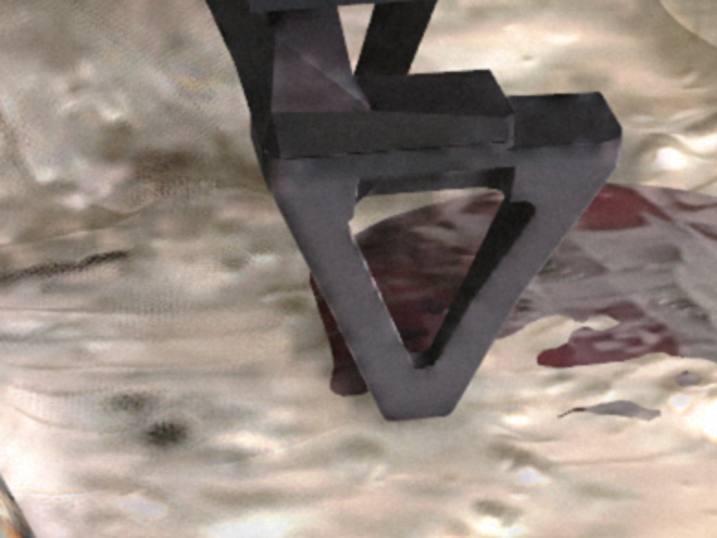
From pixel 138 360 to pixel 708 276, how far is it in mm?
130

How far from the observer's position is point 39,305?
1.792 feet

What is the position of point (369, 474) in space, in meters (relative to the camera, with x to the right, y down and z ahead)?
(0.002, 0.041, 0.488)

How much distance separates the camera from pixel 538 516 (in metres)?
0.47

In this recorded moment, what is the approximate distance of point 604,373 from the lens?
1.689ft

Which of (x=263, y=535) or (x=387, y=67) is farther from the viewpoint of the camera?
(x=387, y=67)

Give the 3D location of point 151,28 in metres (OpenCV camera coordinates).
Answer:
(-0.054, -0.063, 0.632)

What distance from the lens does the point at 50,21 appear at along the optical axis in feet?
2.03

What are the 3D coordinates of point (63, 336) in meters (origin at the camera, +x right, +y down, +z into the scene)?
(-0.065, 0.015, 0.535)

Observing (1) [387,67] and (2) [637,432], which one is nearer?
(2) [637,432]

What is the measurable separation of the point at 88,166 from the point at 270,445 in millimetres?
138

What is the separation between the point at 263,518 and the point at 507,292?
0.07 m

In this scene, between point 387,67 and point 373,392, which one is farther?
point 387,67

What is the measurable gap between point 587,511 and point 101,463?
9.7 centimetres

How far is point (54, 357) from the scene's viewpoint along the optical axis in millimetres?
528

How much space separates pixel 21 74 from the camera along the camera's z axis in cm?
60.8

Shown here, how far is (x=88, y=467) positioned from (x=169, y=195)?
123 millimetres

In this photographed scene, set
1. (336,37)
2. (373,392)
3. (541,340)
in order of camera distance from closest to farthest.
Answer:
1. (336,37)
2. (373,392)
3. (541,340)

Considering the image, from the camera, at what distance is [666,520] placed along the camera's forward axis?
0.47 m

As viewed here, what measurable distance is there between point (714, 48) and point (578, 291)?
14.4 centimetres

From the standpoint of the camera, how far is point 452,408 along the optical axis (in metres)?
0.49

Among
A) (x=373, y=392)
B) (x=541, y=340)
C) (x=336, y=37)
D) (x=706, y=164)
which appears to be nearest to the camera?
(x=336, y=37)

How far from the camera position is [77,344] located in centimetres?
53.3
